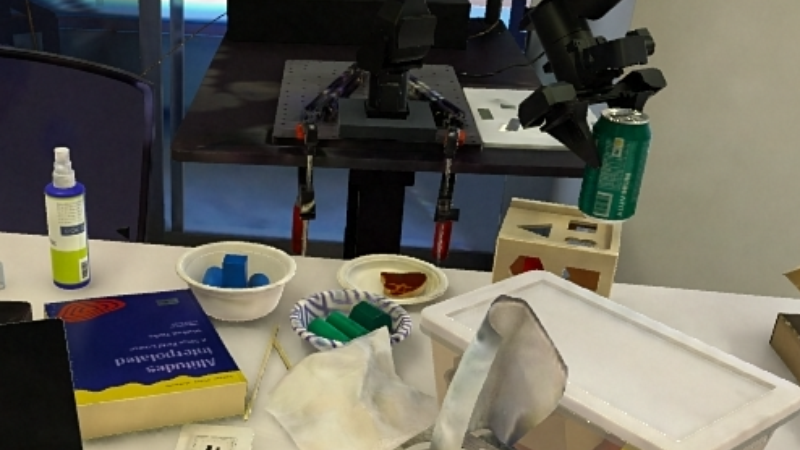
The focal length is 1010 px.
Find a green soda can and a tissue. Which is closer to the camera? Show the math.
Green soda can: at (627, 128), depth ≈ 111.7 cm
Tissue: at (491, 387), depth ≈ 85.6 cm
Depths: 85.6 < 111.7
Answer: tissue
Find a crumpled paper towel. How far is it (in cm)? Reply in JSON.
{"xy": [340, 387], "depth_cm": 111.1}
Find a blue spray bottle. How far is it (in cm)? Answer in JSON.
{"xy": [67, 238], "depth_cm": 132.3}
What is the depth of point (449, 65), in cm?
190.3
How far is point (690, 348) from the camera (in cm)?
101.7
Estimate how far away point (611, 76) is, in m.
1.158
